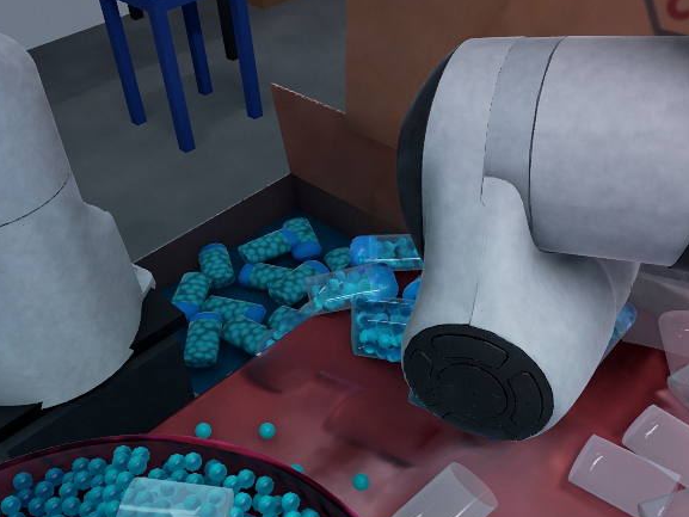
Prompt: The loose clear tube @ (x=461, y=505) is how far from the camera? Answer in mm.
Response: 429

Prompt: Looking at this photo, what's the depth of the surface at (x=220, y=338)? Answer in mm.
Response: 841

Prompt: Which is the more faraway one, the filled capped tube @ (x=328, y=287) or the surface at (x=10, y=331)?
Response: filled capped tube @ (x=328, y=287)

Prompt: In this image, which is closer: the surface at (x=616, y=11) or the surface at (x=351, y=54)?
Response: surface at (x=616, y=11)

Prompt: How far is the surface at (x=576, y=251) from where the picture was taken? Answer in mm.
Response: 331

